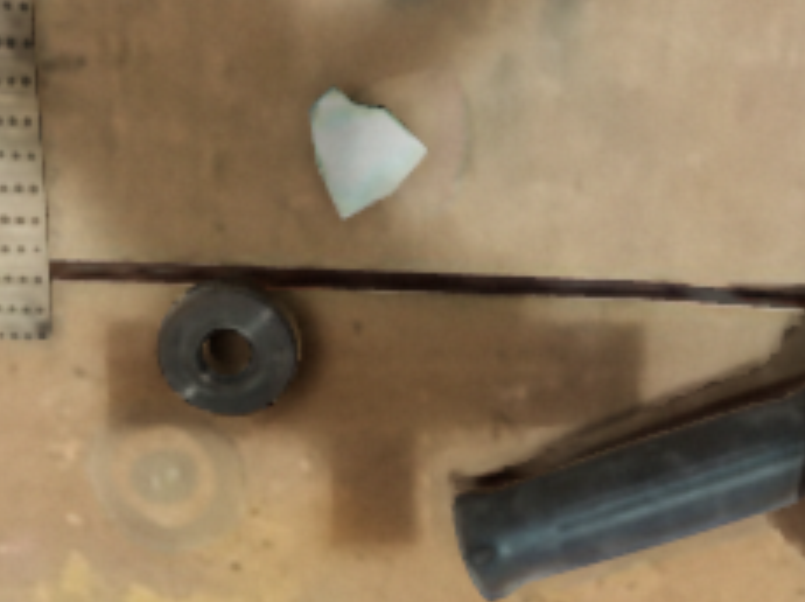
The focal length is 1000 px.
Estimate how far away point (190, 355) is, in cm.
28.6
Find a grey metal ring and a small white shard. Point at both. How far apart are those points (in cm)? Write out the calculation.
Grey metal ring: pixel (271, 344), depth ≈ 28.5 cm
Small white shard: pixel (379, 148), depth ≈ 26.9 cm
Gap in the image plane ≈ 6.2 cm
Depth gap = 28.5 - 26.9 = 1.6 cm
Total distance = sqrt(gap in the image plane^2 + depth gap^2) = sqrt(6.2^2 + 1.6^2) = 6.4 cm
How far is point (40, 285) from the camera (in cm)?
28.6
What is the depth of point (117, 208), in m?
0.280
